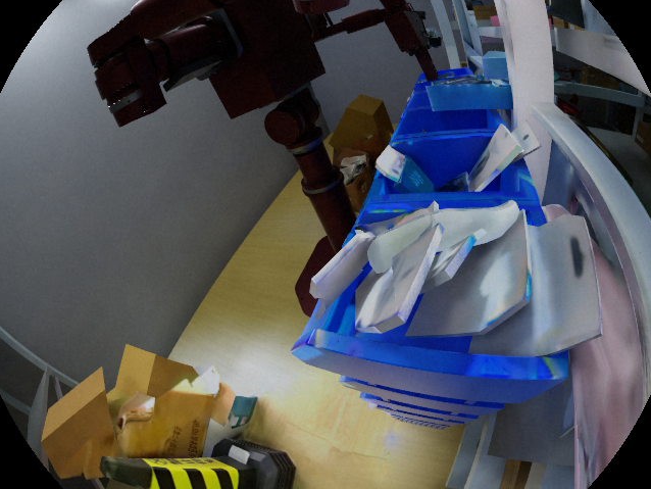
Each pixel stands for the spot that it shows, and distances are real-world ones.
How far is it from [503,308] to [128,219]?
5.586 feet

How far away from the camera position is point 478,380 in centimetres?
8.8

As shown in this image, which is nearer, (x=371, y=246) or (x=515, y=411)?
(x=371, y=246)

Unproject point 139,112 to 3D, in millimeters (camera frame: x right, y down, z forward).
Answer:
(-298, -210, 276)

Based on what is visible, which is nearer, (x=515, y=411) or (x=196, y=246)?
(x=515, y=411)

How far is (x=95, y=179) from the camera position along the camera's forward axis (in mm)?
954

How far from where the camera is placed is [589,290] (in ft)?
0.20

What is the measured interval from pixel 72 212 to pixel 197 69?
1287 millimetres

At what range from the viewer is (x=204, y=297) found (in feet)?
5.64

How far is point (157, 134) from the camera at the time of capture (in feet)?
4.17

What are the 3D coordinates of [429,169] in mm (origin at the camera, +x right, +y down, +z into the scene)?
(122, -87, 264)

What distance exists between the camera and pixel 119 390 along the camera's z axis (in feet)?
2.03

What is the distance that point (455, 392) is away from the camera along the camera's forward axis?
11.8 centimetres

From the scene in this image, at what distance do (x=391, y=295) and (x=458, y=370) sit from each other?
48 mm

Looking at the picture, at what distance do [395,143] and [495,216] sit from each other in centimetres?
17.3

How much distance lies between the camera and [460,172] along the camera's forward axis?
0.809 feet

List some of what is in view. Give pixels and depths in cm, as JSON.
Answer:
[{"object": "flat package", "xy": [461, 309], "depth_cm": 11.8}, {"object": "carton", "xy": [95, 399], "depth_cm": 36.8}]

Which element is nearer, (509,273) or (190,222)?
(509,273)
